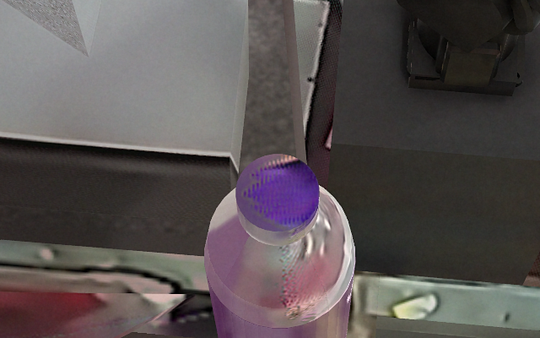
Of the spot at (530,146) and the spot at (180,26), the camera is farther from the spot at (180,26).
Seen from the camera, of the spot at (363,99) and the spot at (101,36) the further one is the spot at (101,36).
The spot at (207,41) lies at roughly 1.68 m from the camera.
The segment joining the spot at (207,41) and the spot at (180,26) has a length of 0.04 m.
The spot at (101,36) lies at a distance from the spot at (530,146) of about 1.01 m.
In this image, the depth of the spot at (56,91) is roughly 1.65 m.
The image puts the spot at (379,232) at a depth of 0.87 m.
